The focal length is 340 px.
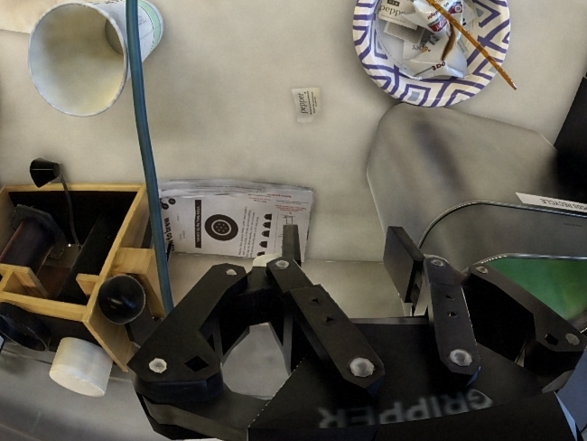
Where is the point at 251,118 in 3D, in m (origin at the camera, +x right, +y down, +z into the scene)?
(-0.043, -0.106, 0.341)

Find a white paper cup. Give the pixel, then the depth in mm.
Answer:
(74, 35), 215 mm

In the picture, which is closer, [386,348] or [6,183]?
[386,348]

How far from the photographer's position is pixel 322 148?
14.42 inches

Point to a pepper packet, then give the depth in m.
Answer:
(309, 107), 0.332 m

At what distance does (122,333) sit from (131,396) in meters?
0.09

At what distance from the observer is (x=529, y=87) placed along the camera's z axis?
0.983 feet

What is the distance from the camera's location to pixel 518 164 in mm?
254

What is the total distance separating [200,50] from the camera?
288 mm

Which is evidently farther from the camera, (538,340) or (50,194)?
(50,194)

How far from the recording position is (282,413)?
66 millimetres

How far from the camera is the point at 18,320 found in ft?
0.80

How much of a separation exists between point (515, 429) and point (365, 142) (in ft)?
1.14

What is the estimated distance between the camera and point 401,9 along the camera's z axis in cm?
25.2

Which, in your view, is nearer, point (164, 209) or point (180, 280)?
point (164, 209)

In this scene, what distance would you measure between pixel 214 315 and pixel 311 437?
55 mm

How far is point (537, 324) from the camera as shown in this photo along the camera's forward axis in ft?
0.28

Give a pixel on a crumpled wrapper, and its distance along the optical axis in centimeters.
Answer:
[435,56], 26.9 centimeters

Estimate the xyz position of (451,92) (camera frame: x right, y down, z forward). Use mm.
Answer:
(150, -123, 284)
